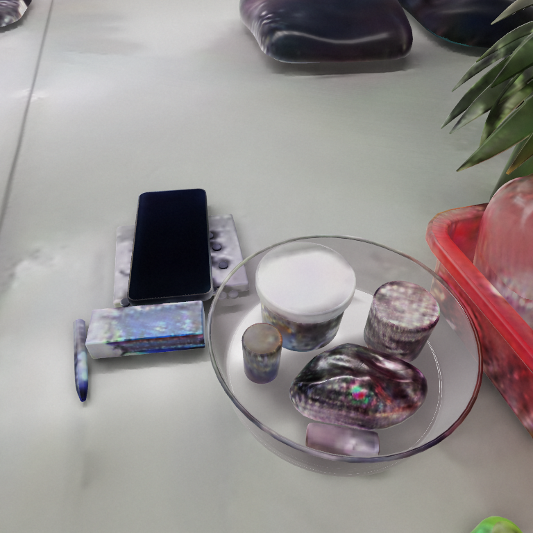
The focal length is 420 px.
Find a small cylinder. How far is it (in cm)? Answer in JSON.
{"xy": [263, 345], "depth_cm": 30.8}
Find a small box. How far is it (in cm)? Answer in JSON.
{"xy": [123, 326], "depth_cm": 34.7}
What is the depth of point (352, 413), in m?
0.295
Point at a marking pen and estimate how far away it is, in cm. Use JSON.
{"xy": [80, 386], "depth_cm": 32.4}
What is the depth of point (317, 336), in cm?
34.0
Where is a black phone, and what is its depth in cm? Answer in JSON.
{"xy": [177, 270], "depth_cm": 39.5}
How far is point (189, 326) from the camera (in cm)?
34.9
